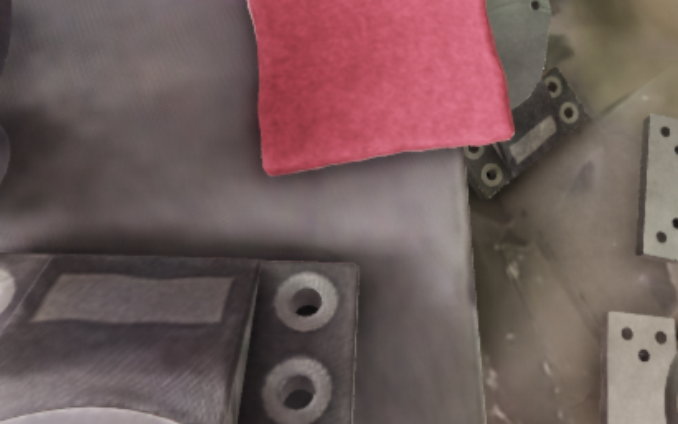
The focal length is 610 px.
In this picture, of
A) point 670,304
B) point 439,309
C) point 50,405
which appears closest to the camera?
point 50,405

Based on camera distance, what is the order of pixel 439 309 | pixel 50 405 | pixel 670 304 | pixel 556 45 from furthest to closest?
pixel 556 45
pixel 670 304
pixel 439 309
pixel 50 405

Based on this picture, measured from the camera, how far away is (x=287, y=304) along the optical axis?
0.771ft

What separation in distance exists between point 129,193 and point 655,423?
0.462 metres

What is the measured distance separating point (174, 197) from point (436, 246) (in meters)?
0.110

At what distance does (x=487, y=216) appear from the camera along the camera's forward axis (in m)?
0.584

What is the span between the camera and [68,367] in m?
0.204

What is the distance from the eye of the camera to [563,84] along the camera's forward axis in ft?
1.910

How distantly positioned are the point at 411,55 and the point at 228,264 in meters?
0.120

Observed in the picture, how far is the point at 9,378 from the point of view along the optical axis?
20.1cm

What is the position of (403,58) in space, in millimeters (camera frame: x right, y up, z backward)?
(29, 70, -271)

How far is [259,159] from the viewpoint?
269 mm

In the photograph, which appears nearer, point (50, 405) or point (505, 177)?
point (50, 405)

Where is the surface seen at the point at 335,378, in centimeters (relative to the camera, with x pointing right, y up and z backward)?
(0.0, -5.6, -22.0)

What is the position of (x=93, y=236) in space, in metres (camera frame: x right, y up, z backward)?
(-0.094, -0.008, -0.263)

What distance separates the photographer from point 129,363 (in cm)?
20.5

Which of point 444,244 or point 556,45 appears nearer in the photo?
point 444,244

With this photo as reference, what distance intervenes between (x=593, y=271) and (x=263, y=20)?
1.422 ft

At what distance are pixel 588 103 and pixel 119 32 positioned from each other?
48.9cm

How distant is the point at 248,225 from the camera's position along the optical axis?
0.864ft

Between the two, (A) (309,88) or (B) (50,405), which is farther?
(A) (309,88)

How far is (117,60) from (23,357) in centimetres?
13.1

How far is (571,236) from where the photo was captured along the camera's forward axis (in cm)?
57.8
